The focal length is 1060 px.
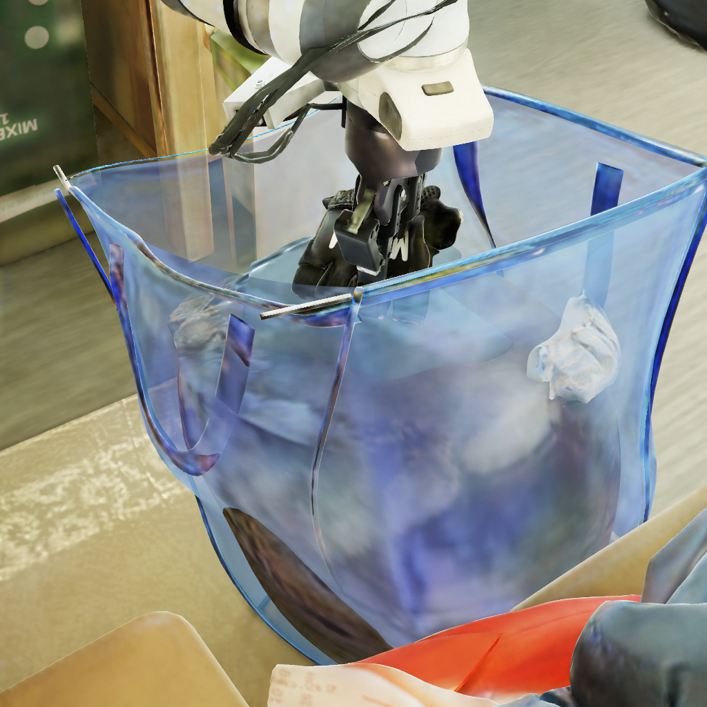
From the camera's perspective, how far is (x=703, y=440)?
4.830ft

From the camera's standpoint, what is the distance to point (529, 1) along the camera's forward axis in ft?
7.877

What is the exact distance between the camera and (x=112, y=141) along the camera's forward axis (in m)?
1.954

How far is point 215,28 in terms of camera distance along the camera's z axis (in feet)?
5.582

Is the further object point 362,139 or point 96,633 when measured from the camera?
point 96,633

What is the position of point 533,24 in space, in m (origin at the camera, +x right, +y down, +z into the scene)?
(0.393, -0.718, 2.322)

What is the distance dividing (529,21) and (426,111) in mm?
1777

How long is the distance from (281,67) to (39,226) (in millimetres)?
1033

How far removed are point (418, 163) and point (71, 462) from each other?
0.816 metres

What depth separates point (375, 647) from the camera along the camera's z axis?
958 millimetres

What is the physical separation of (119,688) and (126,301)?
0.463 meters

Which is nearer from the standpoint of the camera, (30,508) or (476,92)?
(476,92)

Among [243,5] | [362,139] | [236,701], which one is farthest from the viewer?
[362,139]

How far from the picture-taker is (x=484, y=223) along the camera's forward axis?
99.1cm

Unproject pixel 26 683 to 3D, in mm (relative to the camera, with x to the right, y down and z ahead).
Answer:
(-136, 137, 442)

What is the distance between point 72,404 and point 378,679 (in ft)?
3.114

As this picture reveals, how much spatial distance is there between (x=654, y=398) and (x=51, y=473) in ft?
2.767

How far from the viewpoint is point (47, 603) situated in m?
1.253

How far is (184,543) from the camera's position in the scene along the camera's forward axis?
1319mm

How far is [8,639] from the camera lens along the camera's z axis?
1218 millimetres

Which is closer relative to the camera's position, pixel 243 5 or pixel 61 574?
pixel 243 5

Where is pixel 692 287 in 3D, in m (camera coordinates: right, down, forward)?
(0.542, -0.106, 1.704)

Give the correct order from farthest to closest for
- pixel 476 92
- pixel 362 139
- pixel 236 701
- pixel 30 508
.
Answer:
1. pixel 30 508
2. pixel 362 139
3. pixel 476 92
4. pixel 236 701
